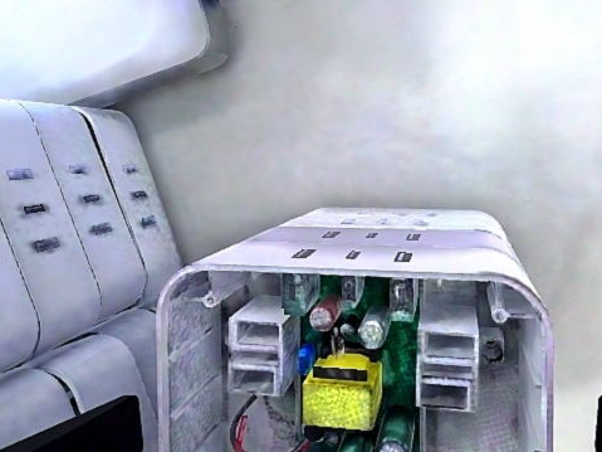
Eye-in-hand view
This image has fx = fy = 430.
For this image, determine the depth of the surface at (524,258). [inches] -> 6.9
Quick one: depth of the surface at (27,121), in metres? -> 0.180
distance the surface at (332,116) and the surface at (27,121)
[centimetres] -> 11.3
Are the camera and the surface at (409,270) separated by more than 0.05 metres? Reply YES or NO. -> YES
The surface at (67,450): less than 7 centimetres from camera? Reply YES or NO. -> NO
